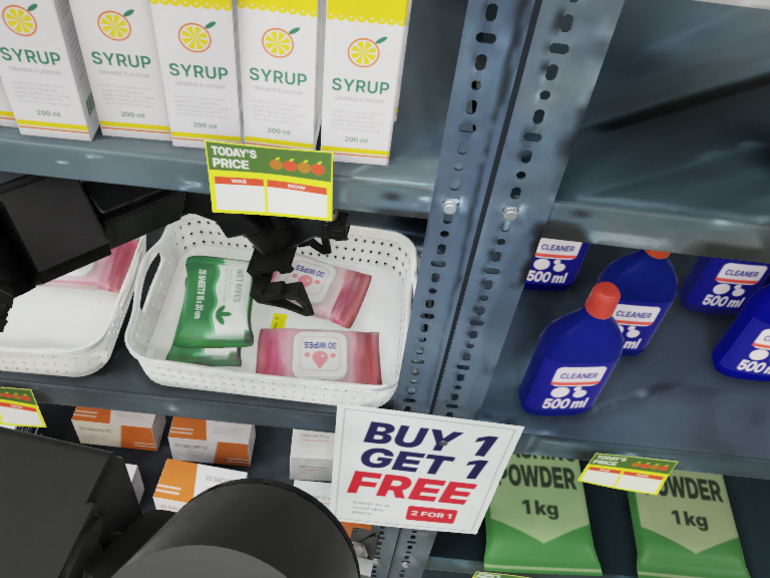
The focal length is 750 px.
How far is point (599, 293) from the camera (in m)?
0.796
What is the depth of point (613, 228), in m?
0.653
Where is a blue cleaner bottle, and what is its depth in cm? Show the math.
Pixel: (555, 386)
Edge pixels: (542, 332), (611, 371)
Span in pixels = sqrt((611 - 542)**2 + (371 - 332)**2) = 79 px
Physical span ~ 9.6 cm
Distance = focal length * physical span / span in pixels = 750 * 9.6 / 79 = 91.1 cm
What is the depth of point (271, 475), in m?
1.280
